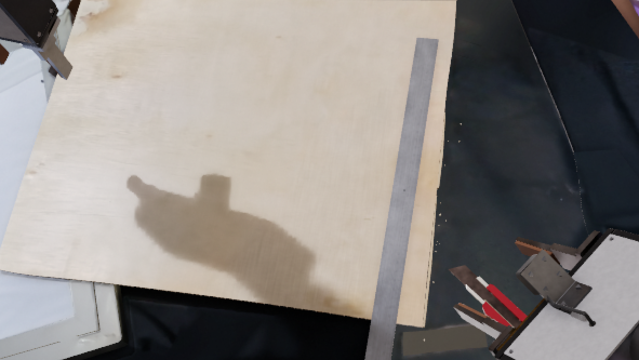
<question>Tell me how far it is between the light plywood board at (235, 150) and the silver metal ruler at (415, 124). (Unit: centimetres)</question>
<answer>21.6</answer>
<question>Camera-to-silver metal ruler at (415, 124) range? (Unit: centimetres)</question>
<answer>98.1</answer>
<question>Range to the light plywood board at (235, 150)? (Unit: centimetres)</question>
<answer>99.8</answer>
<question>Distance of pixel (53, 280) relative to pixel (180, 184)? (Unit: centimetres)</question>
<answer>18.8</answer>
<question>How far would I have to move to get from pixel (628, 34) to pixel (330, 106) in a straight line? (Unit: centimetres)</question>
<answer>35.4</answer>
